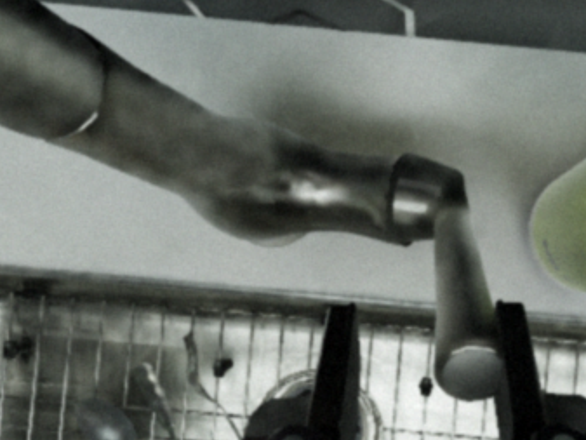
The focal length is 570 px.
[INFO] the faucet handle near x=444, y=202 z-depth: 203 mm.
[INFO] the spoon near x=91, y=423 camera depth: 537 mm.
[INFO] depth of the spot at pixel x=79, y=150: 150 mm.
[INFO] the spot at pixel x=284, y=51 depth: 310 mm.
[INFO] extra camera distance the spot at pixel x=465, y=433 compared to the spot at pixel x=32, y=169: 163 mm.
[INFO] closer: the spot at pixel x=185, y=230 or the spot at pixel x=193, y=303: The spot at pixel x=185, y=230.
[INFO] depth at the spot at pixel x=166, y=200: 317 mm.
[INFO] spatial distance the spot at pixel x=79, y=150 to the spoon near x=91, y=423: 451 mm.
